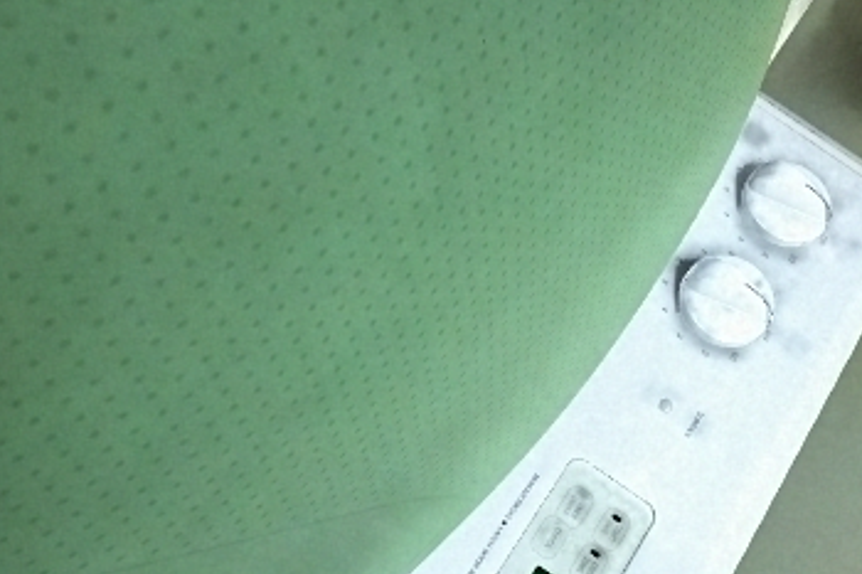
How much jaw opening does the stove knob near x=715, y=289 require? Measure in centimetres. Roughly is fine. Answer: I'd say 5 cm.
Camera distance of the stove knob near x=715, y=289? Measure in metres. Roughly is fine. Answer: Estimated at 0.52 m.
